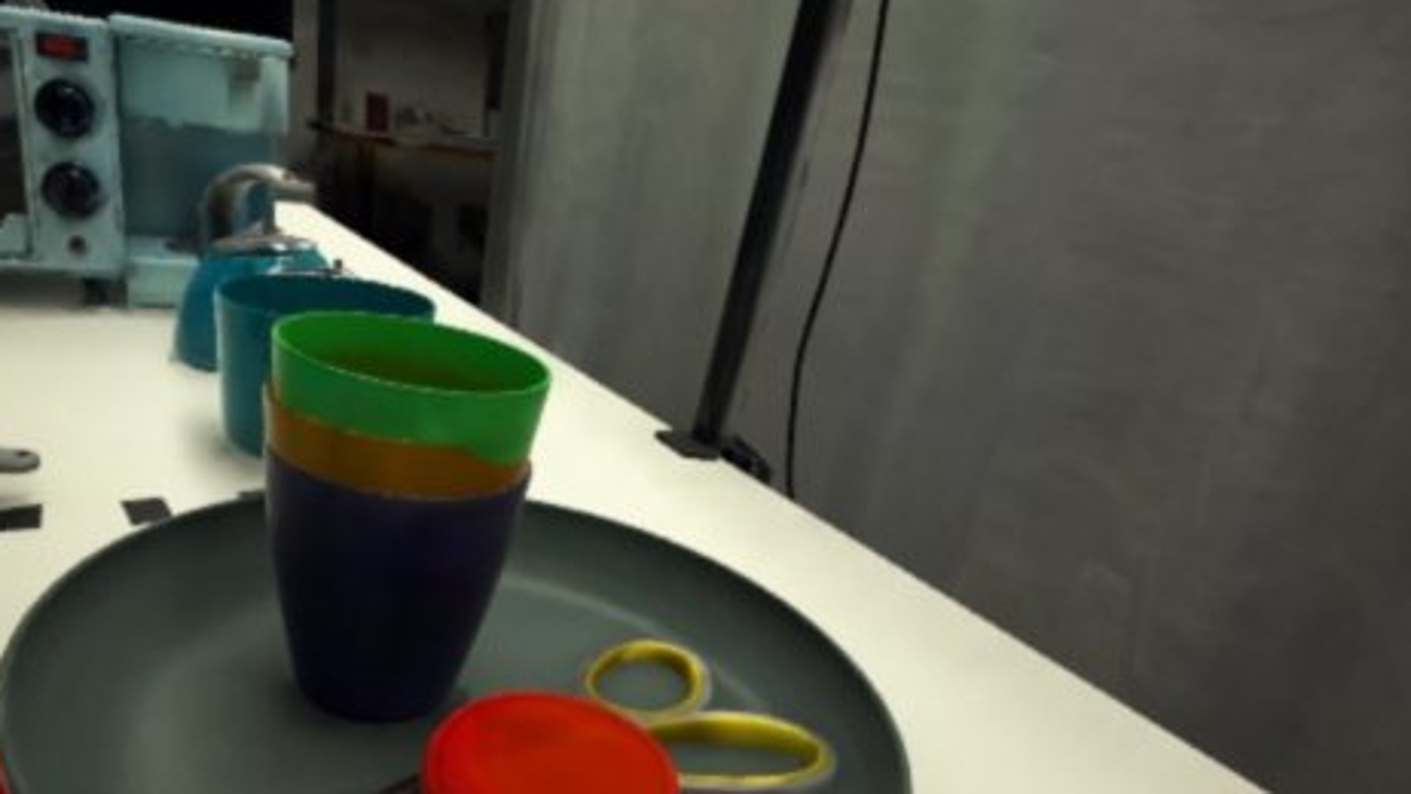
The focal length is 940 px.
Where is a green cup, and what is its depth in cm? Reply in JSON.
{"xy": [459, 367], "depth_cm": 29.8}
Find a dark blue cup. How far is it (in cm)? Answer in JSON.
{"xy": [355, 584], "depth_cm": 25.0}
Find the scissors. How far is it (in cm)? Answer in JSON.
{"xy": [731, 728], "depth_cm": 30.6}
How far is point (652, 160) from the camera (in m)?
1.41
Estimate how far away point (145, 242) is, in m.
0.78
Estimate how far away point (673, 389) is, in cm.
142.8
